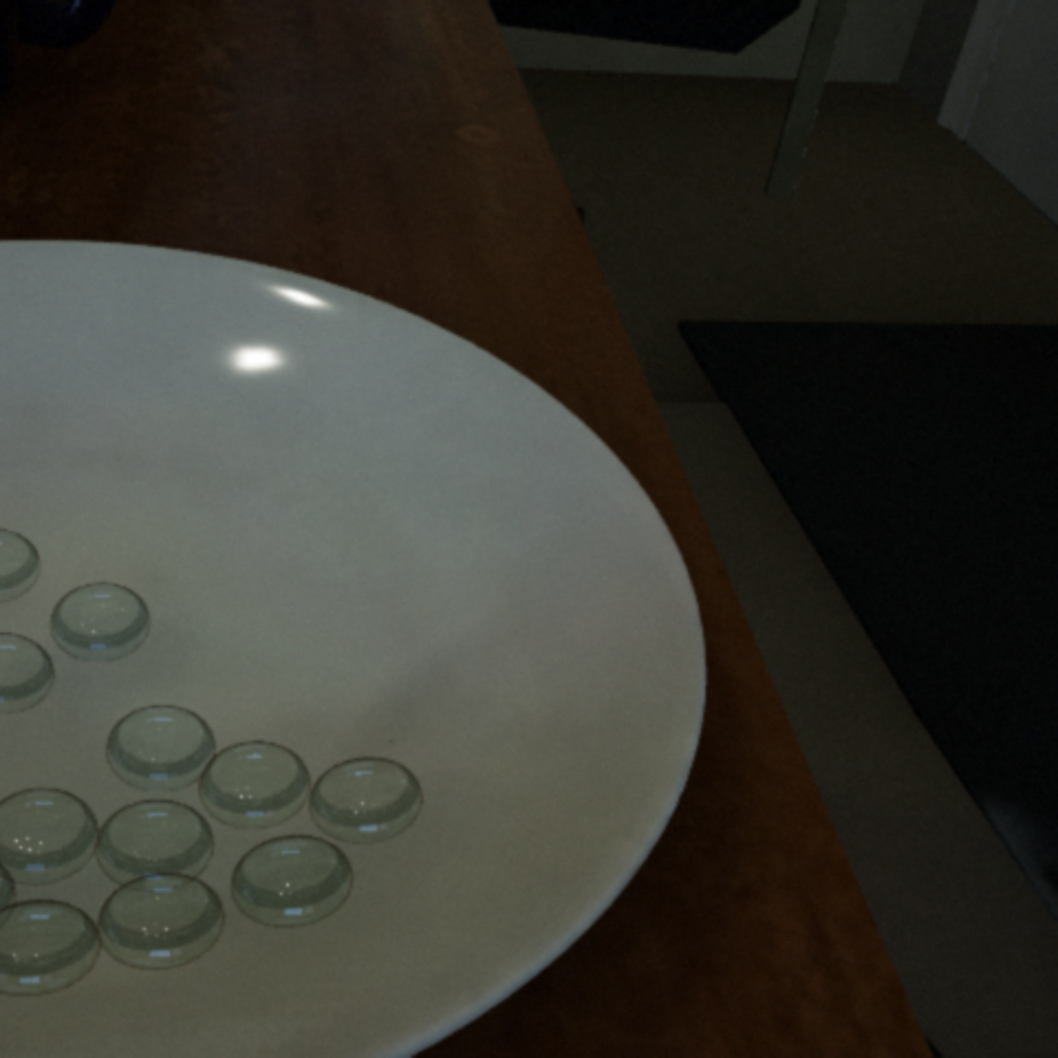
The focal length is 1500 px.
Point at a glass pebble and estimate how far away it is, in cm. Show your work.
Location: (250, 785)
Edge pixels: (198, 784), (310, 784)
Apparent size = 310 - 198 = 112 px
Real size ≈ 1.7 cm
Distance from the camera = focal length * real size / apparent size = 1500 * 1.7 / 112 = 22.8 cm
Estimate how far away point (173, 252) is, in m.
0.34
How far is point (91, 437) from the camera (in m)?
0.31
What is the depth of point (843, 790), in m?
1.38
